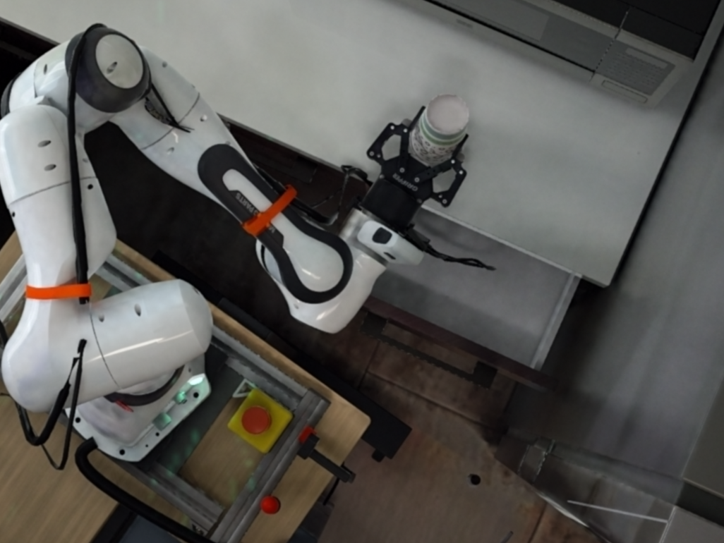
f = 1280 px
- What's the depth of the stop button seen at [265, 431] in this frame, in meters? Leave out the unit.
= 1.80
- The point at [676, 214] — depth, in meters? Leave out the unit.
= 1.60
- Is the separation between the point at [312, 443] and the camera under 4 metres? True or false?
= true
